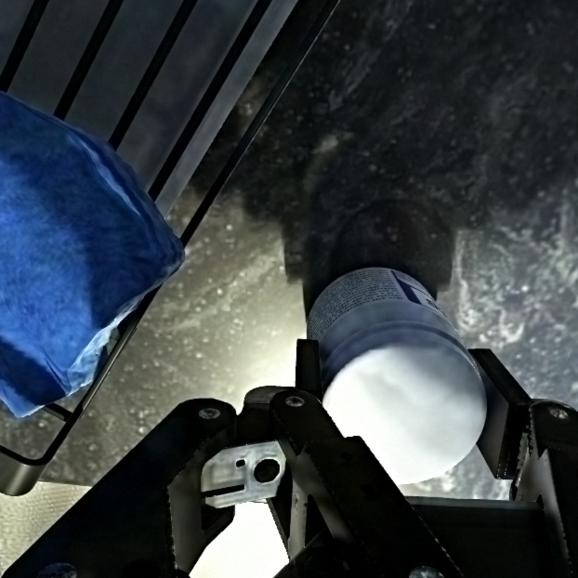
What's the difference between how far the surface at (539, 329) is and how far the surface at (106, 503) is from the camera?
=> 11.8 cm
What distance is the surface at (350, 366) from the camera at?
=> 13.6 cm
How far away from the viewer does the surface at (338, 505) sit?
=> 8.0 cm
How far off is the surface at (112, 244) from whoever took this picture?
=> 11.7 cm
